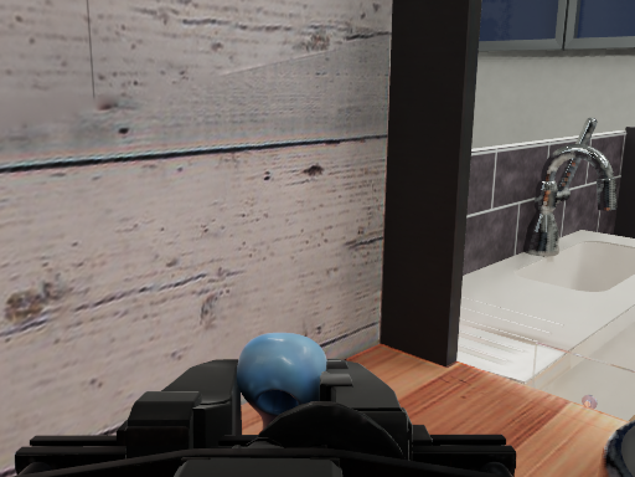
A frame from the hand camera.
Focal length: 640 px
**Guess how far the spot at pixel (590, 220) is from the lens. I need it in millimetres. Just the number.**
691

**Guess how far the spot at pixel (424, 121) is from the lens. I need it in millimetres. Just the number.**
330

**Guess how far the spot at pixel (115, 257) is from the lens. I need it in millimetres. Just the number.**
242

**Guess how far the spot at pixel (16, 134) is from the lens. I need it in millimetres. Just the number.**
209

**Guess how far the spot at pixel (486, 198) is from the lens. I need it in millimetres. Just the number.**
517

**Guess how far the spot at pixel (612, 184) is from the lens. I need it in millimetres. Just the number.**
527

